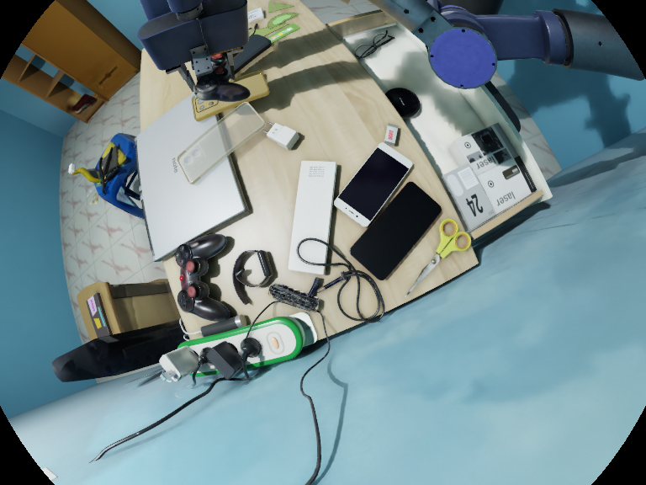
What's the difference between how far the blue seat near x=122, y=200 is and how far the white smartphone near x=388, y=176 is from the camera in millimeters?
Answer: 573 mm
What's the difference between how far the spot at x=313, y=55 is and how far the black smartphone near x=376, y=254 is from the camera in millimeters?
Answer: 61 mm
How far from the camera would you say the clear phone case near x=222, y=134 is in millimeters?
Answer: 429 mm
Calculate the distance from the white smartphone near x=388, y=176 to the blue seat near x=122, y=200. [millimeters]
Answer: 1268 mm
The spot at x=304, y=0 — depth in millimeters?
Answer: 1341 mm
